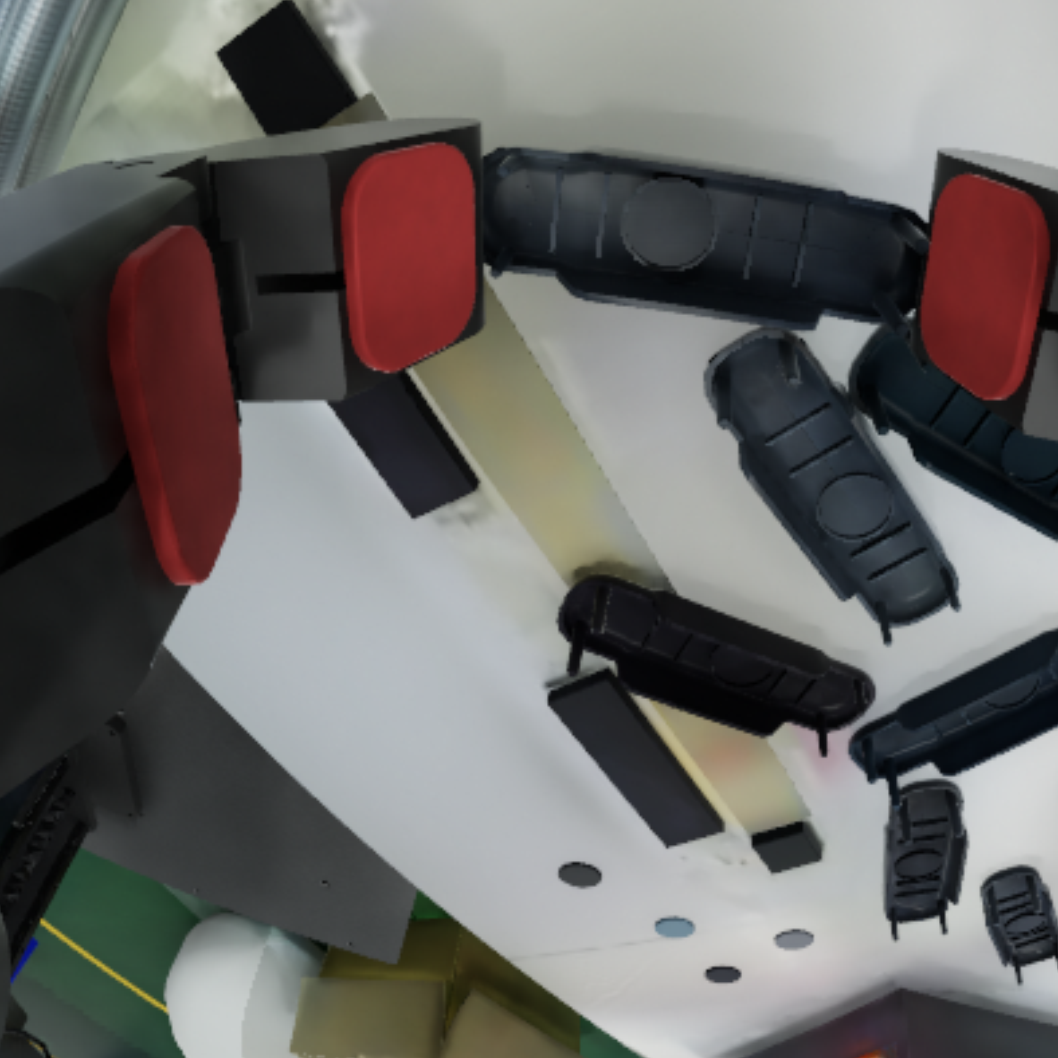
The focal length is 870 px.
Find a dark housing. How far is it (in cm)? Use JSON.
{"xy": [903, 581], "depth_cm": 21.1}
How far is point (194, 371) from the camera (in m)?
0.080
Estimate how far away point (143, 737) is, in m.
0.707
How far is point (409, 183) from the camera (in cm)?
12.2
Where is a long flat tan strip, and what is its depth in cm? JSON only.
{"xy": [514, 457], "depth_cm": 20.3}
